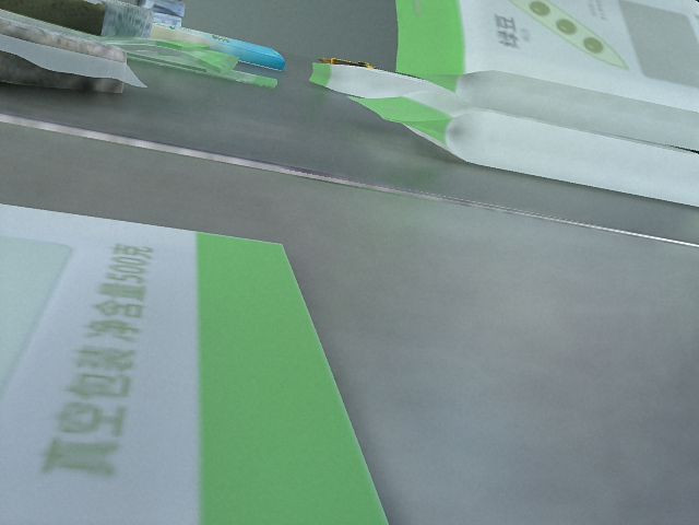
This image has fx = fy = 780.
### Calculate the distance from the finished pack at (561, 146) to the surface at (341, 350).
About 15.3 inches, straight-line.

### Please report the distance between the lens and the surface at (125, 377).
Maybe 4.5 inches.

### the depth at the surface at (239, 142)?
Maybe 14.8 inches.

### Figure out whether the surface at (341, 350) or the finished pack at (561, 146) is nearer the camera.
The surface at (341, 350) is the nearer one.

